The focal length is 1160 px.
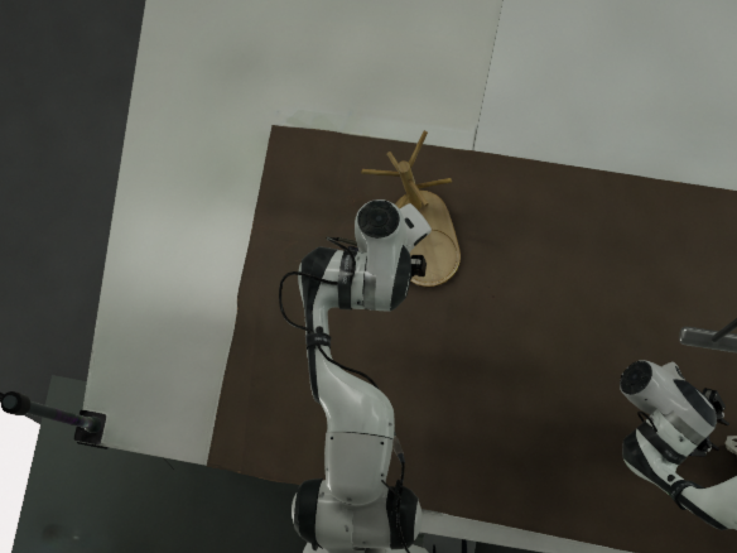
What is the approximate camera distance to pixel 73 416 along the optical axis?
7.886ft

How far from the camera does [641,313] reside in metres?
2.506

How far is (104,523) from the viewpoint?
3.271m

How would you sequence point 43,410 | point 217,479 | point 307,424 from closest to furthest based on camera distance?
point 43,410
point 307,424
point 217,479

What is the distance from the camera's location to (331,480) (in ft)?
6.066

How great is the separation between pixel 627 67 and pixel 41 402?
1.899 metres

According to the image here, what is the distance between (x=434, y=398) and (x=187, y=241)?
0.667 meters

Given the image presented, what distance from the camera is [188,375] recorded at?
257.0 cm

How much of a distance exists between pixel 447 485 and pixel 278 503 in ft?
2.957

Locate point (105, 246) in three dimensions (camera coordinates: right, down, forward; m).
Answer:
(-0.787, -0.089, 3.437)

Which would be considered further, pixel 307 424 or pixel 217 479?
pixel 217 479

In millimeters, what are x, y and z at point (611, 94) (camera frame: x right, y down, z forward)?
(535, -402, 2607)

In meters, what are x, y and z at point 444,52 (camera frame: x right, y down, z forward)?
(0.172, -0.509, 2.671)

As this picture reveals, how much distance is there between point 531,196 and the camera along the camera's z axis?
257.9cm

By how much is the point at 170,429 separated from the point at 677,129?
1.292 meters

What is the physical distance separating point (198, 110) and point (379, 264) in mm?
977

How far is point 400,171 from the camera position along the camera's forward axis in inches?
91.06

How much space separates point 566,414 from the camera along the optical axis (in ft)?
8.128

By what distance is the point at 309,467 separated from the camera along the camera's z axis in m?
2.496

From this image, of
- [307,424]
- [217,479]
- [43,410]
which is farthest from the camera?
[217,479]

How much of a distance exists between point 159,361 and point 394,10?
970mm

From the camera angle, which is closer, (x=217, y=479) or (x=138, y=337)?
(x=138, y=337)

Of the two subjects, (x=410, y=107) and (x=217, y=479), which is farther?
(x=217, y=479)
